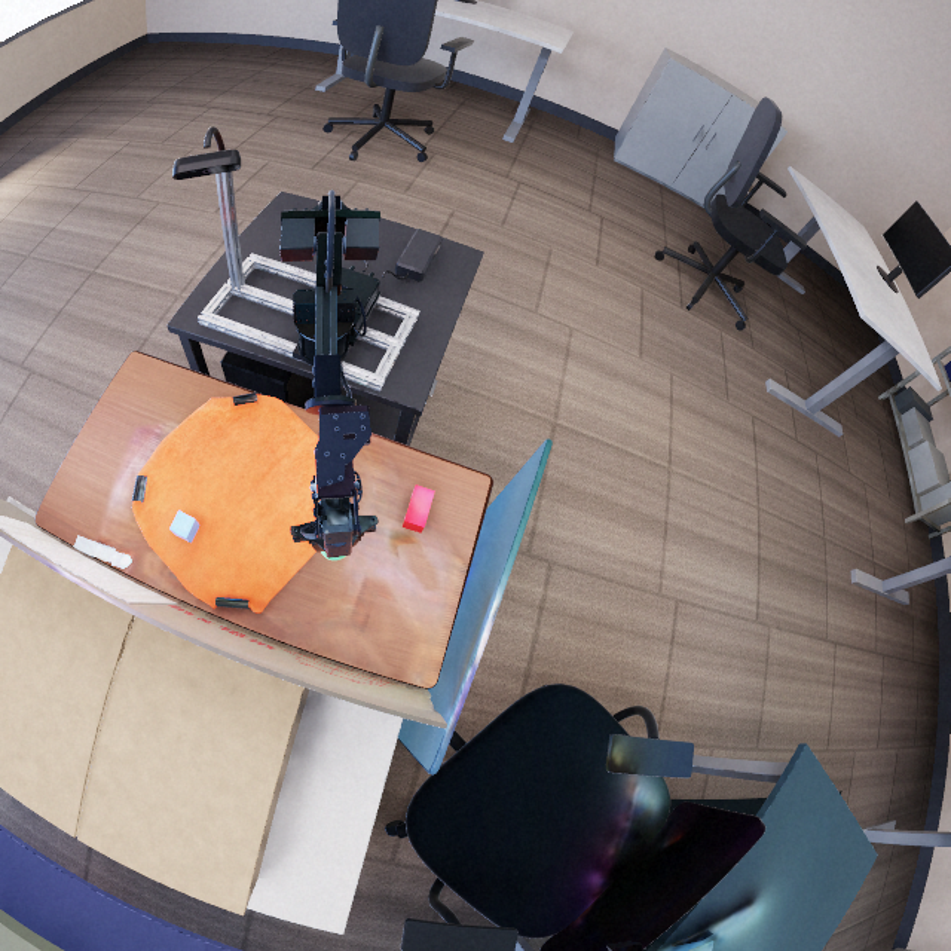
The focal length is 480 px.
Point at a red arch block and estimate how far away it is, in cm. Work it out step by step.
Position in the image: (416, 502)
Opposite edges: (412, 530), (425, 487)
Span in the image = sqrt((425 - 412)^2 + (530 - 487)^2) = 45 px
Real span ≈ 6.4 cm
Distance = focal length * real span / span in the image = 480 * 6.4 / 45 = 68.3 cm
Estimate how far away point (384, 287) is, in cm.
91.8
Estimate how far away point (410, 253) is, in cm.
93.0
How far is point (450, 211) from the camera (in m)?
2.05
